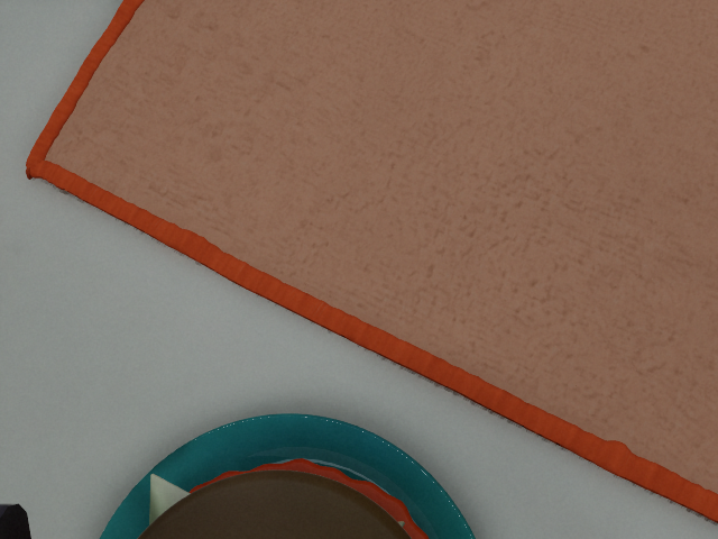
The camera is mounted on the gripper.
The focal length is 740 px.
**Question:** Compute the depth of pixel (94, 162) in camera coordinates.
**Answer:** Close to 226 mm.

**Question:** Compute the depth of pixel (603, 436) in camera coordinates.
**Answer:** Close to 180 mm.

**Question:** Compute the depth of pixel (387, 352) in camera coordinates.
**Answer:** Close to 195 mm.

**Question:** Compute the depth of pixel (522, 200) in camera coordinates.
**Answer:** Close to 205 mm.

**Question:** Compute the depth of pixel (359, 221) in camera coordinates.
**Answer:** Close to 209 mm.

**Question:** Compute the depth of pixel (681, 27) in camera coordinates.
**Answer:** Close to 215 mm.

